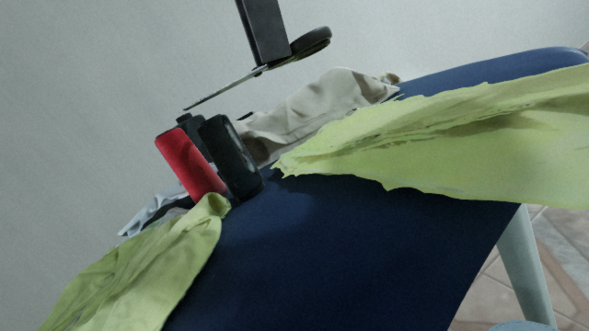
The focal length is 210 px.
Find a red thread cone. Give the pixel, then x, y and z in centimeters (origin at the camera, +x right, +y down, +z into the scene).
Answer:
[182,156], at (-17.1, -1.3, 32.7)

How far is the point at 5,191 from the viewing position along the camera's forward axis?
2.070 feet

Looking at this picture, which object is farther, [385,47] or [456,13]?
[456,13]

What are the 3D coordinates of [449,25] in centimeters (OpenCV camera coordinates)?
(84.2, -76.2, 115.7)

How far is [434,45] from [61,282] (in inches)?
74.54

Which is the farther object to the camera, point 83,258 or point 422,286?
point 83,258

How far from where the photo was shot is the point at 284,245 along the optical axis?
0.172m

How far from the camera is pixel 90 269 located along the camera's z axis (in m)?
0.299

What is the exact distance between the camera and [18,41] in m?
0.598

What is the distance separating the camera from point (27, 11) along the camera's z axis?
23.44 inches

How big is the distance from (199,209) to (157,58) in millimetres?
695

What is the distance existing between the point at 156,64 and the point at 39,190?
53.2 cm

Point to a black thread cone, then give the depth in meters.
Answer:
(225, 154), 0.284 meters

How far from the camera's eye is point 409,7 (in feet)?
3.444

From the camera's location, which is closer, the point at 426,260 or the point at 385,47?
the point at 426,260

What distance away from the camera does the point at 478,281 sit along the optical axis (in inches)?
28.84

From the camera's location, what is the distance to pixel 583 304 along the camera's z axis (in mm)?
574

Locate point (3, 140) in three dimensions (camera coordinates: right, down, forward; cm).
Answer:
(-83.9, -7.3, 61.4)

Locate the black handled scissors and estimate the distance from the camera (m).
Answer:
(315,39), 0.201 m

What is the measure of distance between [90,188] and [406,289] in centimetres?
93.7
